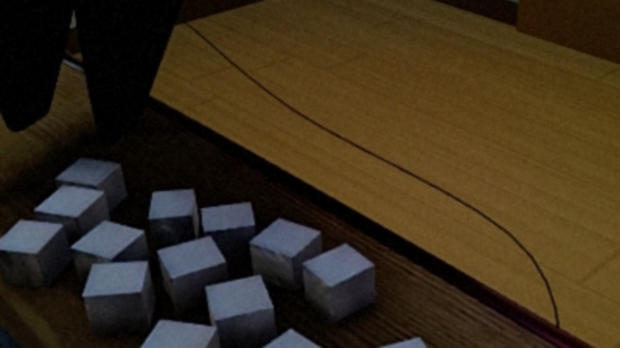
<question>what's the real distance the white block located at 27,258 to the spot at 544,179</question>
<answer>1559 millimeters</answer>
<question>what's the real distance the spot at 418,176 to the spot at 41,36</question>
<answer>1502 millimeters</answer>
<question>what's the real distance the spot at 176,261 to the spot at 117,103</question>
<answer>41 millimeters</answer>
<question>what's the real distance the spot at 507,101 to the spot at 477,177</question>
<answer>384 millimeters</answer>
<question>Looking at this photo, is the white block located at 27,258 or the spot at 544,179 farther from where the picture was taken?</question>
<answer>the spot at 544,179</answer>
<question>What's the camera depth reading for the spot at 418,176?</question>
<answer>1678 millimeters</answer>
